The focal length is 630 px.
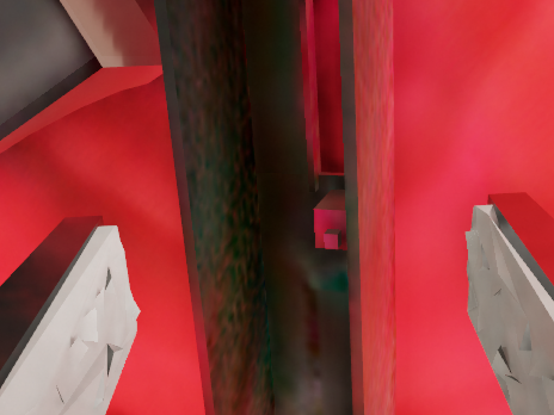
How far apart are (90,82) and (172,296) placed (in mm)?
51

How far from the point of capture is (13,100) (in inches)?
3.14

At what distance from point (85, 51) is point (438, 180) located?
0.053m

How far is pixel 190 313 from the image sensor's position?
119 millimetres

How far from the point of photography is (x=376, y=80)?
0.262 feet

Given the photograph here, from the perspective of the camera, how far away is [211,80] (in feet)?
0.281

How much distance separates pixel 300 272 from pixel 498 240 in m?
0.046

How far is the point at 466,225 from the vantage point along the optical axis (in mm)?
95

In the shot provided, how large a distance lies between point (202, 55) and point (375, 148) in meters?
0.026

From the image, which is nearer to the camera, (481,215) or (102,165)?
(481,215)

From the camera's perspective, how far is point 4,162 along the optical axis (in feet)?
0.402

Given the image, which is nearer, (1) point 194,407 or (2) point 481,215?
(2) point 481,215

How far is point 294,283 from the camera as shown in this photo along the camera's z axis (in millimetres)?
106

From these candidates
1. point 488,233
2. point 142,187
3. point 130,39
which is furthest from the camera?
point 142,187

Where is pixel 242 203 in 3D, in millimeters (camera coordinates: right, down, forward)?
(-5, -1, 98)

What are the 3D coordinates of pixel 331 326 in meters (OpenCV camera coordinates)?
(0.009, 0.020, 0.106)

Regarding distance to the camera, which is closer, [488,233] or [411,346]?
[488,233]

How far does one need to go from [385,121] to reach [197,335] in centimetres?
4.0

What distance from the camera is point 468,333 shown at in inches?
3.95

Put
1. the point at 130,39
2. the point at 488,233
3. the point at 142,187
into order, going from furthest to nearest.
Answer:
1. the point at 142,187
2. the point at 130,39
3. the point at 488,233

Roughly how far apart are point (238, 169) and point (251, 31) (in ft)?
0.068

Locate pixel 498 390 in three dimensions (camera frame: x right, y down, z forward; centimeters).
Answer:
(3.6, 3.0, 10.2)

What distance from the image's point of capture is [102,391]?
0.063 m
